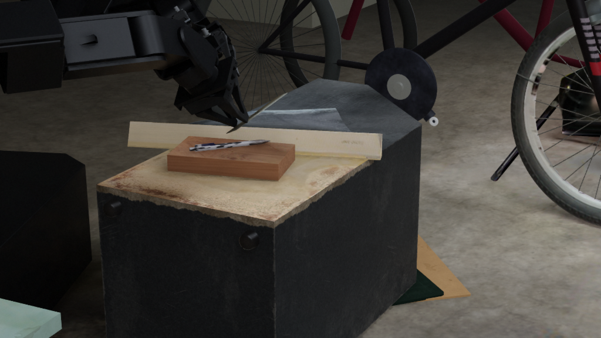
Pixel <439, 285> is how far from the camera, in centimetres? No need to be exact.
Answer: 220
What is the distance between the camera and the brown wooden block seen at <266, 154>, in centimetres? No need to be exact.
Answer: 182
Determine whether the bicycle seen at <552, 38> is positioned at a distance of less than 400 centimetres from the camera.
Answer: yes
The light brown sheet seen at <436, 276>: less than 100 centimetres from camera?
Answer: no
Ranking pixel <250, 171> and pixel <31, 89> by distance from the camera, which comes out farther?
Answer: pixel <250, 171>
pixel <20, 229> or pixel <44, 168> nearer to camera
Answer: pixel <20, 229>
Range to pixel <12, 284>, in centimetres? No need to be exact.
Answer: 183
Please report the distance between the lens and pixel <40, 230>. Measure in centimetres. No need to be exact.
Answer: 195
